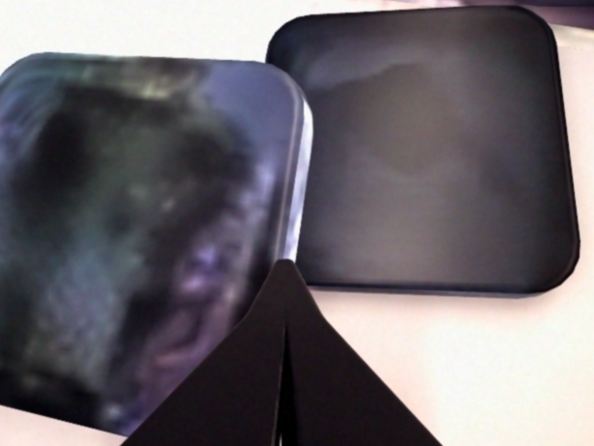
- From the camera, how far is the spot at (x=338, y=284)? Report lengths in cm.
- 15.5 centimetres
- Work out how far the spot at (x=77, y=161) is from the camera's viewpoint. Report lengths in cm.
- 13.0 centimetres
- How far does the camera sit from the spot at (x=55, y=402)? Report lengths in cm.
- 11.7 centimetres
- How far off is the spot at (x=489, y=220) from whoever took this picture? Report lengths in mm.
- 154 millimetres
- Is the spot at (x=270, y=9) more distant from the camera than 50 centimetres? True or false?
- False
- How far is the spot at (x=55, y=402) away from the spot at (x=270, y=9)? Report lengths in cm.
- 17.9 centimetres
